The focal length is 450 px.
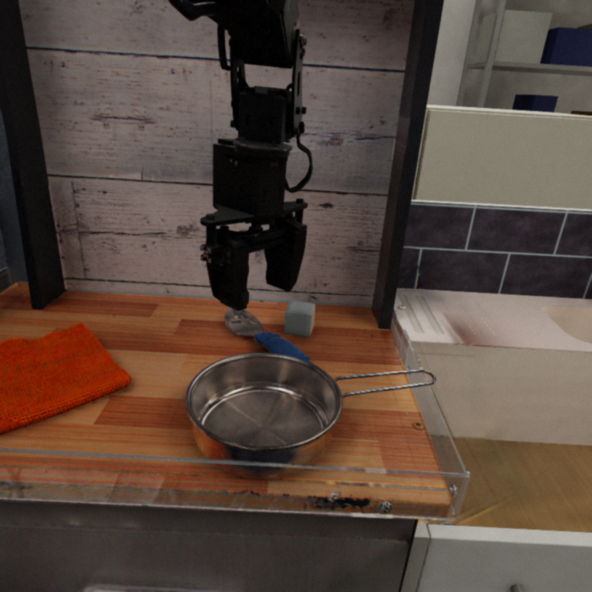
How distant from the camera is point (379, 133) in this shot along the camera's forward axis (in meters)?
0.406

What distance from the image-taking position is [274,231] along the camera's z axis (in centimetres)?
33.7

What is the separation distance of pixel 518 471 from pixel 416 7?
39.3 centimetres

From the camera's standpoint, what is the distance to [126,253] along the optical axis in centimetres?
46.0

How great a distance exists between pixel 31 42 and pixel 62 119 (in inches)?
2.47

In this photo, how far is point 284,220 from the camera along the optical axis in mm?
346

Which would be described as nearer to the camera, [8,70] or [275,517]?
[275,517]

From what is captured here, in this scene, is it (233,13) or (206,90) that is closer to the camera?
(233,13)

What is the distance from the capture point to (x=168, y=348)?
384mm

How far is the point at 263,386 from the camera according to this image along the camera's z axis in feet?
1.111

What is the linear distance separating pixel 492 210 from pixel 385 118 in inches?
5.66

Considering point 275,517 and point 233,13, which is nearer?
point 233,13

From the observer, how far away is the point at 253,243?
324 mm

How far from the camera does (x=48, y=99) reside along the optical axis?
0.401m

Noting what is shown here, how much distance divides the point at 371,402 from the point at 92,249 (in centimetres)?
32.0

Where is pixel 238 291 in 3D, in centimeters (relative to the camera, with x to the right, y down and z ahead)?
(-4.0, -0.3, 31.1)

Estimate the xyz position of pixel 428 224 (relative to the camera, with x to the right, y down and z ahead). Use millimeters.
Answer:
(133, -72, 451)
